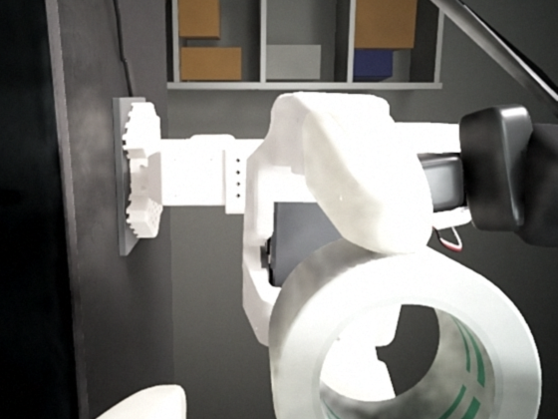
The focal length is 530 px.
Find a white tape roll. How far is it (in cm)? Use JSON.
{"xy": [497, 392], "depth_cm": 7.9}
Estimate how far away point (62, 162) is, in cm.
14.2
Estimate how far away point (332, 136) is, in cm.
10.3
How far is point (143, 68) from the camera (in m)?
0.504
